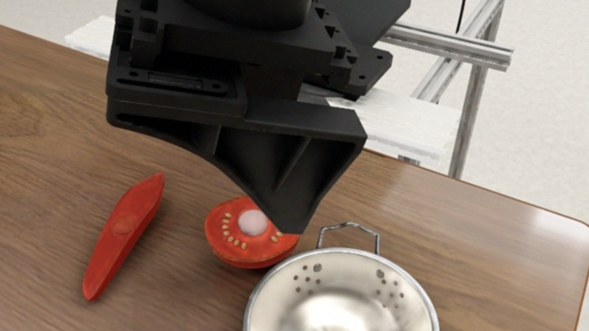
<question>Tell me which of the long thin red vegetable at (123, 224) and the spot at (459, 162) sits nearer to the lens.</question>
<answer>The long thin red vegetable at (123, 224).</answer>
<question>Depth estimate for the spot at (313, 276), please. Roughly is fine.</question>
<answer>Approximately 32cm.</answer>
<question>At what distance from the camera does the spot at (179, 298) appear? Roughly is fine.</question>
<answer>Approximately 34cm.</answer>
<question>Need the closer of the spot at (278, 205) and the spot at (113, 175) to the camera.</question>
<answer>The spot at (278, 205).</answer>
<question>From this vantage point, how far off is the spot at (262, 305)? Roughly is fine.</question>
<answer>Approximately 30cm.</answer>
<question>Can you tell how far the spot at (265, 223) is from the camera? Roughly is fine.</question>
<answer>Approximately 34cm.</answer>
